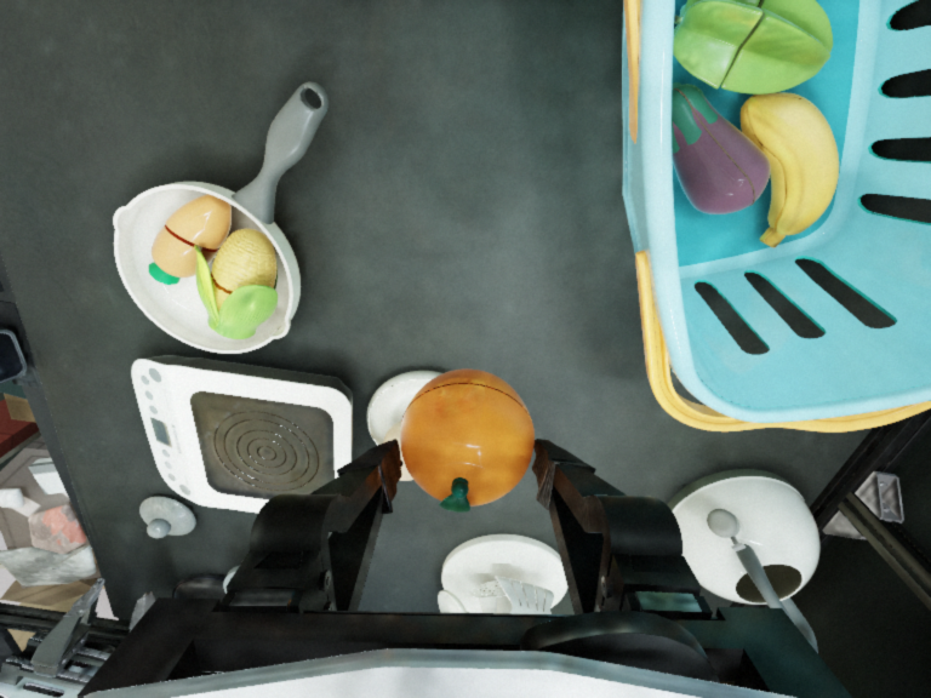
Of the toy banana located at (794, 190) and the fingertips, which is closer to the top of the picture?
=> the toy banana located at (794, 190)
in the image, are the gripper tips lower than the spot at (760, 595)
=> no
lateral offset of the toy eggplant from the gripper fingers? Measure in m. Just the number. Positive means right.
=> 0.137
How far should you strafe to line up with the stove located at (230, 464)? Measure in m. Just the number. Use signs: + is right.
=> -0.203
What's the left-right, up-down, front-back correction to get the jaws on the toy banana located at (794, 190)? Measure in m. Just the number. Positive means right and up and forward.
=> (0.191, 0.118, 0.090)
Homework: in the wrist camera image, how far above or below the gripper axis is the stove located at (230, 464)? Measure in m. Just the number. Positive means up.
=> -0.100
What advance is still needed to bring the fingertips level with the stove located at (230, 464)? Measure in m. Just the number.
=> 0.154
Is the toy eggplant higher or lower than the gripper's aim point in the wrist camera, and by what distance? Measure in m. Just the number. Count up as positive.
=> 0.127
